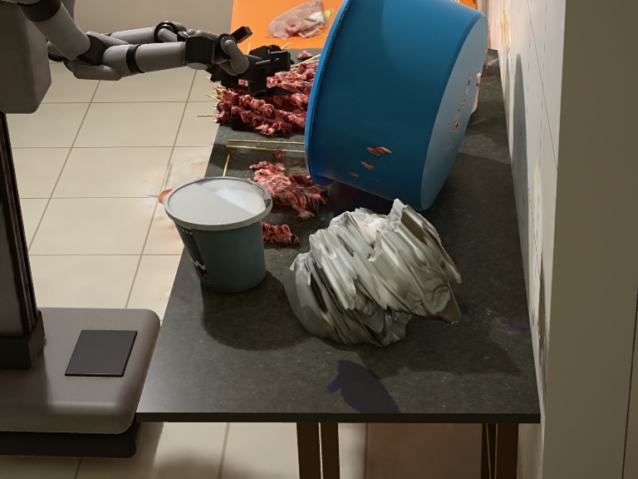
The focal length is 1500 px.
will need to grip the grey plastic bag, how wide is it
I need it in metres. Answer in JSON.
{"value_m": 0.32}
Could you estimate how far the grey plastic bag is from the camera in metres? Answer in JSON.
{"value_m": 2.84}
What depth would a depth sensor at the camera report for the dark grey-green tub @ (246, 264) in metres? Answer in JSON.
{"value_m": 2.97}
